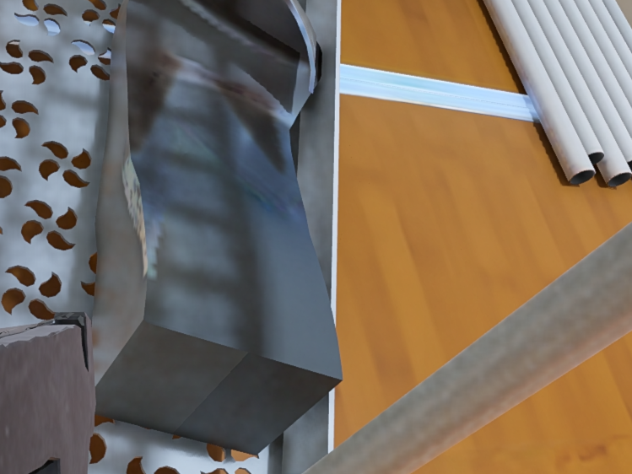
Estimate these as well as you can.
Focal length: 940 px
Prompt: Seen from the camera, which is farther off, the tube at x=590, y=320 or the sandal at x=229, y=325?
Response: the sandal

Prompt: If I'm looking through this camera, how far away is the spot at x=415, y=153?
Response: about 509 mm

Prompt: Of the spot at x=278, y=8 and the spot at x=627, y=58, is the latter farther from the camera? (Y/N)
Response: Y

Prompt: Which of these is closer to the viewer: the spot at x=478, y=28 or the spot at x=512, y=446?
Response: the spot at x=512, y=446

